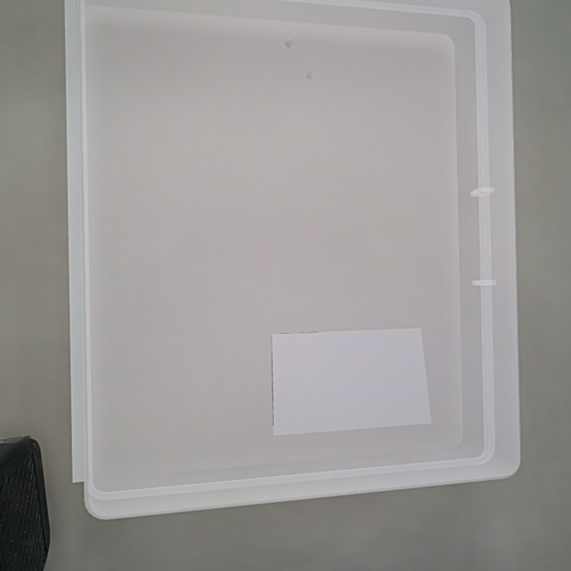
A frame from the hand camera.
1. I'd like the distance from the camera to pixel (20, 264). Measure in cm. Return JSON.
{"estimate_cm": 16.3}
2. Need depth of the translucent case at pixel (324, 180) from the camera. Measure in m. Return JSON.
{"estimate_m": 0.149}
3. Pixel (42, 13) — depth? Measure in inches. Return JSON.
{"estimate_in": 6.5}
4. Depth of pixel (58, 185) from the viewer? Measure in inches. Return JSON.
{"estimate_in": 6.5}
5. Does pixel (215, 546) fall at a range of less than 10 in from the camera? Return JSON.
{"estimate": true}
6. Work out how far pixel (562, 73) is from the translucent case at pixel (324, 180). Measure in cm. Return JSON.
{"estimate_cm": 9.0}
